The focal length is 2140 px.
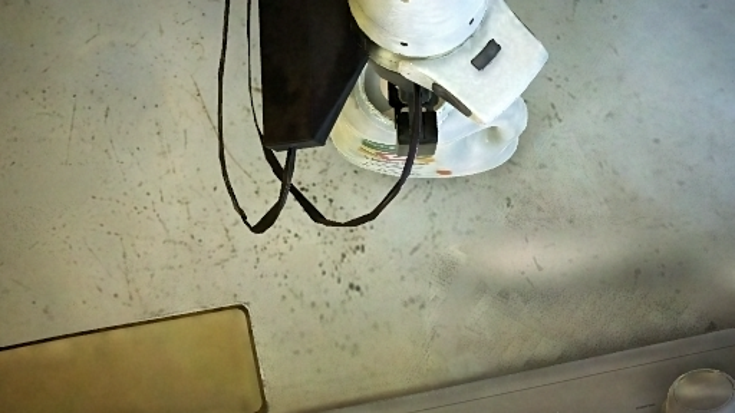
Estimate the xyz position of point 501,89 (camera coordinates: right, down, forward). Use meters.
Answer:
(0.084, -0.073, 1.342)

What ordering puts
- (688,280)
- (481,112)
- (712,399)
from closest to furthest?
(481,112)
(712,399)
(688,280)

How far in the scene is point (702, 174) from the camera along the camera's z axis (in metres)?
1.73

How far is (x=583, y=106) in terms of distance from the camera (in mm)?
1747

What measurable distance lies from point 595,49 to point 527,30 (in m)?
0.42

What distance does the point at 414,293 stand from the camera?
5.644ft

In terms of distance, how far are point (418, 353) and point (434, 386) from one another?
0.097 ft

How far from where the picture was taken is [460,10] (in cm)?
125.2

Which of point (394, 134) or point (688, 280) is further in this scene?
point (688, 280)

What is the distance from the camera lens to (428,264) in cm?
172.5

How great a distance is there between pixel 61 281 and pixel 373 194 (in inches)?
10.36

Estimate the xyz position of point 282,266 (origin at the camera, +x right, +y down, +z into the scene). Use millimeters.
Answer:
(-69, 48, 1729)

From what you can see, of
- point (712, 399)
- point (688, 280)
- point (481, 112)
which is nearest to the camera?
point (481, 112)

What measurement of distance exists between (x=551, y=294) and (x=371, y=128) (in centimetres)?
24.6

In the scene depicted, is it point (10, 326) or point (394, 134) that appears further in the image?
point (10, 326)

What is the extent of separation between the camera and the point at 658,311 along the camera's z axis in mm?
1705

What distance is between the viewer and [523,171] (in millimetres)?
1738

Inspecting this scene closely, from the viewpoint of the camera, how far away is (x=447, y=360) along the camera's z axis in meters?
1.71

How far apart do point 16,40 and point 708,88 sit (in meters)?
0.57

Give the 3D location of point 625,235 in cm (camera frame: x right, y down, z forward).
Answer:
(20.7, 2.4, 172.1)

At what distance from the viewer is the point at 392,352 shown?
1.71 meters

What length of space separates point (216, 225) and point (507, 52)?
18.15 inches

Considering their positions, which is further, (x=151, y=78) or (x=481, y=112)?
(x=151, y=78)
